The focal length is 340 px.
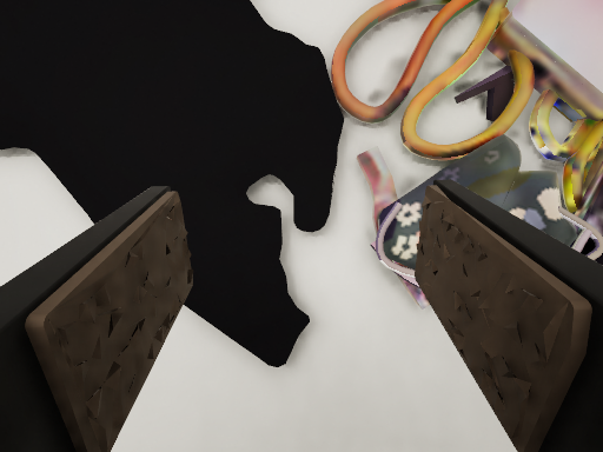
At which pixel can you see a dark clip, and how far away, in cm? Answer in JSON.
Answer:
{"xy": [495, 87], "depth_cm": 20.9}

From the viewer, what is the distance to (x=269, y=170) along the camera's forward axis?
0.663ft

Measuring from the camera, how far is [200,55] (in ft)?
0.655

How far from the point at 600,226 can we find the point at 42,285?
0.784 feet

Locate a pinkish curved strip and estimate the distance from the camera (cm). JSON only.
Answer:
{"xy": [382, 181], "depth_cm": 19.9}

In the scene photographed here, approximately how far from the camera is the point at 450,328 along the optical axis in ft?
0.213

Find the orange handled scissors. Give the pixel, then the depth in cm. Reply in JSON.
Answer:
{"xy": [433, 153], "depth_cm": 19.7}

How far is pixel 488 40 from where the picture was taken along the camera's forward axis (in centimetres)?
20.1

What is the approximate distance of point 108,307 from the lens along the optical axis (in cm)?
4.7

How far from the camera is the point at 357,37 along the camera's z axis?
20.7cm

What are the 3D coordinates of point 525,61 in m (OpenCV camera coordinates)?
(0.130, -0.095, 0.198)

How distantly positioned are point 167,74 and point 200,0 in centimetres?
5.0

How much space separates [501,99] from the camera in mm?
208

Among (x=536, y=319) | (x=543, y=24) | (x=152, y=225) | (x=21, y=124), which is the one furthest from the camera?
(x=21, y=124)

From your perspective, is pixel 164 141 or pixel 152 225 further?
pixel 164 141

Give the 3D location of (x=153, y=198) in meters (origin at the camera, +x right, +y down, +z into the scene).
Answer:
(-0.030, -0.006, 0.069)

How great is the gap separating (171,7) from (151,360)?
21.7cm

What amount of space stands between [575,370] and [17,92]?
10.85 inches

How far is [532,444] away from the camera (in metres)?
0.044

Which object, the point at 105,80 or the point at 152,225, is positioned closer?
the point at 152,225
